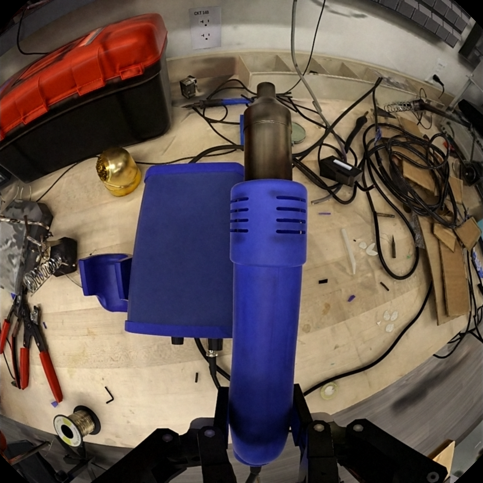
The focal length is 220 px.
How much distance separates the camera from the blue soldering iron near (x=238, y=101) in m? around 0.412 meters
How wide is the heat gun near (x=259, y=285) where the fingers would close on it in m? around 0.031 meters
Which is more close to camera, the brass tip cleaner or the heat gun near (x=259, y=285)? the heat gun
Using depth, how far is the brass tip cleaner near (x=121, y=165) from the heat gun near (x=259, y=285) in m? around 0.302 meters
